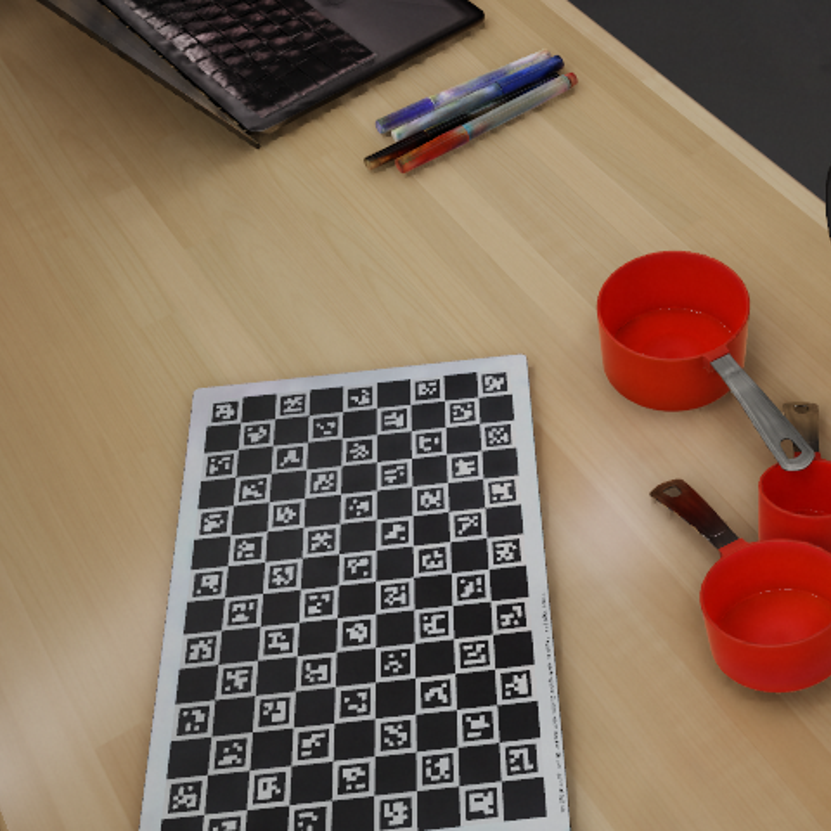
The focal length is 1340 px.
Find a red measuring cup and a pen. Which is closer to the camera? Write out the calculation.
Red measuring cup: pixel (760, 622), depth ≈ 67.7 cm
Pen: pixel (456, 94), depth ≈ 96.8 cm
Depths: 67.7 < 96.8
Closer to the camera: red measuring cup
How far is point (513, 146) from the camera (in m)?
0.941
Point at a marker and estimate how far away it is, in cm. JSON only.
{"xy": [553, 87], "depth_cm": 96.5}
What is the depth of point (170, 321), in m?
0.850
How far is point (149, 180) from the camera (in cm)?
94.1
